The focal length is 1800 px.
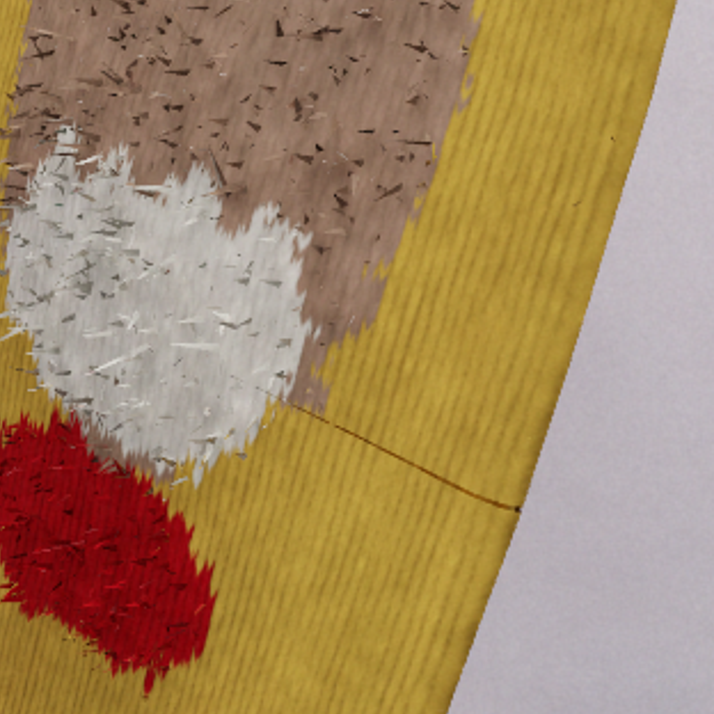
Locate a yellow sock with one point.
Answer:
[184, 451]

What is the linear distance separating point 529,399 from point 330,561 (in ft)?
0.063

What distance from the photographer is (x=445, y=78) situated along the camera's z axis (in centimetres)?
11.5

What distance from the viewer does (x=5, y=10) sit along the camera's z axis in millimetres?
144

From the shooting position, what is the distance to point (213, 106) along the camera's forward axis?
0.414 ft

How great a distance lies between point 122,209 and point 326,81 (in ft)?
0.066

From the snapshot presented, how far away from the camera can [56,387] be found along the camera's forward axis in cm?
14.1

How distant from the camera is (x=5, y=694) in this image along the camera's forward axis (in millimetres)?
148

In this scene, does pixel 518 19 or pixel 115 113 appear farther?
pixel 115 113

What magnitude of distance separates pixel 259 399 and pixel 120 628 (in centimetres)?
2.4

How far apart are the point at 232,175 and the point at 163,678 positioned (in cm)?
3.8

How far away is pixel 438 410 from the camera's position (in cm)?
11.7

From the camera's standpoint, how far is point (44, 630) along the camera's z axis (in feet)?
0.473

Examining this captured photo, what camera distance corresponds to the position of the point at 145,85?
0.428 ft

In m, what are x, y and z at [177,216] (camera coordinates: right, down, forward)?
(-0.013, -0.010, 0.128)

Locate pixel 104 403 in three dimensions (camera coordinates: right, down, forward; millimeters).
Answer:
(-19, 4, 136)
